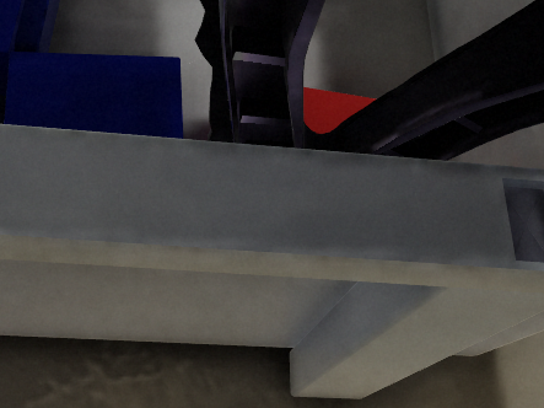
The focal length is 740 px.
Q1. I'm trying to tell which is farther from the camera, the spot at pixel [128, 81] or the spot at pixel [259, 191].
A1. The spot at pixel [128, 81]

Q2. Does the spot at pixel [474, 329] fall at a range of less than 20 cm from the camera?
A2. Yes

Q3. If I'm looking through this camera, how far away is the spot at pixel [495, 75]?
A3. 8 cm

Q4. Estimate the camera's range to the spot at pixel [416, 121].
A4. 9 cm

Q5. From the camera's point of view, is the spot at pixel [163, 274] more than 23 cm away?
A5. No

